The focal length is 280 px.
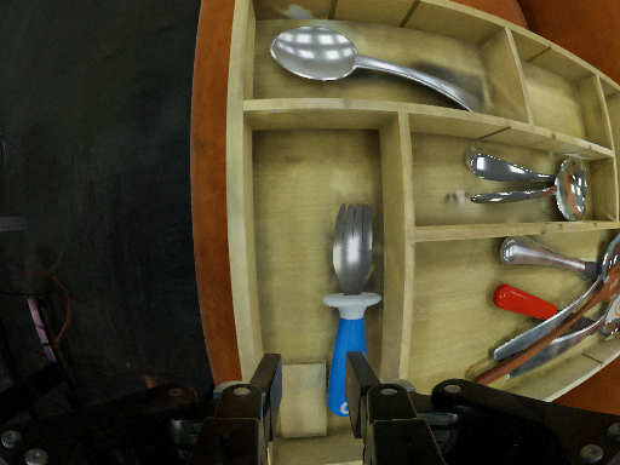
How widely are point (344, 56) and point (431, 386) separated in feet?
0.756

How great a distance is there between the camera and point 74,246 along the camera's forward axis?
0.718m

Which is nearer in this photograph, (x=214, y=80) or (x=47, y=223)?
(x=214, y=80)

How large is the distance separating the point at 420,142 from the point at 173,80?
2.671 ft

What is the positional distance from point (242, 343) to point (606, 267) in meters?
0.349

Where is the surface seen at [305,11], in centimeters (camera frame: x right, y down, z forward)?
(-0.3, -14.0, 14.1)

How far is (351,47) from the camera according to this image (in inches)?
5.74

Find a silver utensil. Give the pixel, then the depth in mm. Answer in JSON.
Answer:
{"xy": [514, 256], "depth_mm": 159}

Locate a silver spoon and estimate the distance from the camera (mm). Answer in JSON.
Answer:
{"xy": [569, 185], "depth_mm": 164}

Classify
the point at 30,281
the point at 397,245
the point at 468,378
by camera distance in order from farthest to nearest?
1. the point at 30,281
2. the point at 468,378
3. the point at 397,245

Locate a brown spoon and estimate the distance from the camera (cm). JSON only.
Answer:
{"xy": [613, 280], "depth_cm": 16.8}

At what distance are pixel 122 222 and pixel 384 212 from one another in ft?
2.683

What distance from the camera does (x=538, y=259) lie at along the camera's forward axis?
16.4cm

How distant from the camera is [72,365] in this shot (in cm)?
74.6

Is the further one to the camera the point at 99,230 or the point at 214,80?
the point at 99,230

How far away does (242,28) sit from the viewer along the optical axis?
118 millimetres

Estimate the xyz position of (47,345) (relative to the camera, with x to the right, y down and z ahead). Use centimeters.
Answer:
(-99.2, 42.8, 68.1)

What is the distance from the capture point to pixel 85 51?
0.671 meters

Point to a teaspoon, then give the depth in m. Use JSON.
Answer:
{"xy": [515, 172], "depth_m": 0.159}

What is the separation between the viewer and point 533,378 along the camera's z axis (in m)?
0.181

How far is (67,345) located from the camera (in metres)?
0.740

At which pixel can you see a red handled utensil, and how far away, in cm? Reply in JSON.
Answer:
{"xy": [517, 298], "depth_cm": 16.0}
